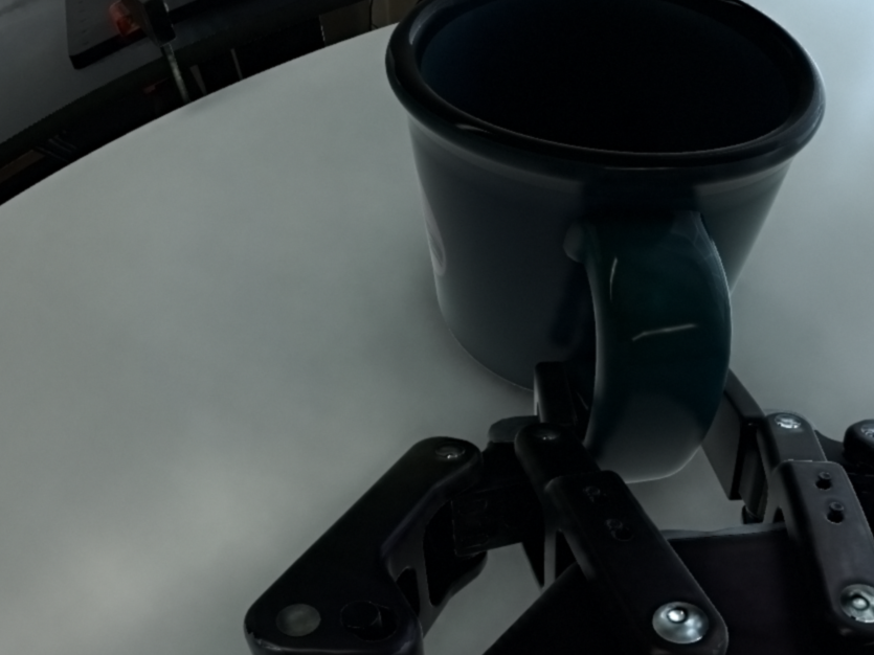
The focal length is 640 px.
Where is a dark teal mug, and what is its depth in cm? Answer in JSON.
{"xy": [538, 114], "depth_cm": 20.2}
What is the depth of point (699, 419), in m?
0.12
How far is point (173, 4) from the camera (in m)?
0.31
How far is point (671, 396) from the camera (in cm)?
11.5
